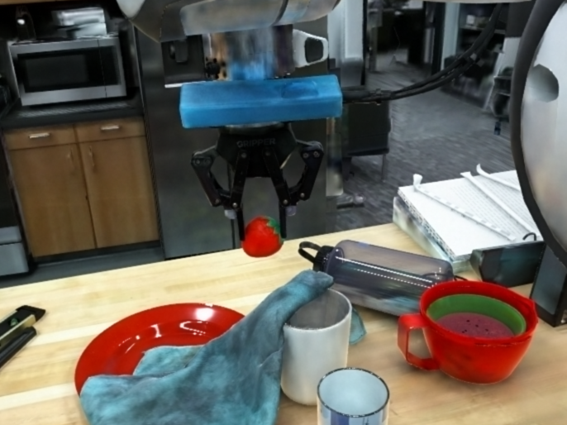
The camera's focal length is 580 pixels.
Q1. The red toy — how wide is it in reality? Roughly is fine. Reply in plain English.
A1. I'd put it at 4cm.

Q2. What's the depth to the teal cloth near (x=192, y=415)? Roughly is fine. Reply in plain English.
A2. The depth is 67cm.

